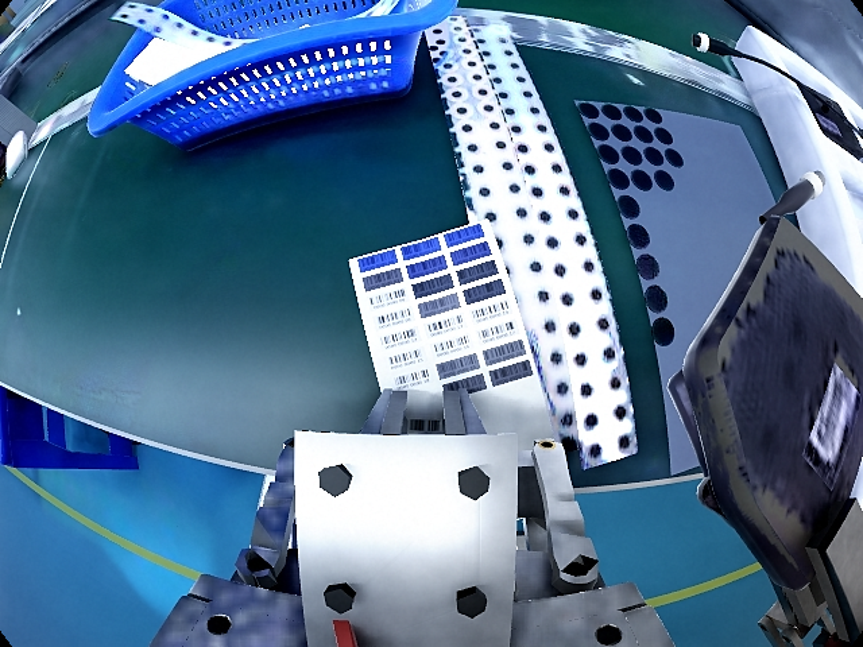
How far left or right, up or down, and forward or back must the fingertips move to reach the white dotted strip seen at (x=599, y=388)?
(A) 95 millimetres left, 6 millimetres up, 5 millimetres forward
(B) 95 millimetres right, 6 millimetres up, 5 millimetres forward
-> (B)
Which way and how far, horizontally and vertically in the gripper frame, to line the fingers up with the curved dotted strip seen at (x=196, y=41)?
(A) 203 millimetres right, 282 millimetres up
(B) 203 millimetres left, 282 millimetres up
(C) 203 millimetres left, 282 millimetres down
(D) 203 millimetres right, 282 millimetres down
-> (B)
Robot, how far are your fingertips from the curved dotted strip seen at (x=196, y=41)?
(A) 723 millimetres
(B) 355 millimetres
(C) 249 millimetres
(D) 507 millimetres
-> (B)
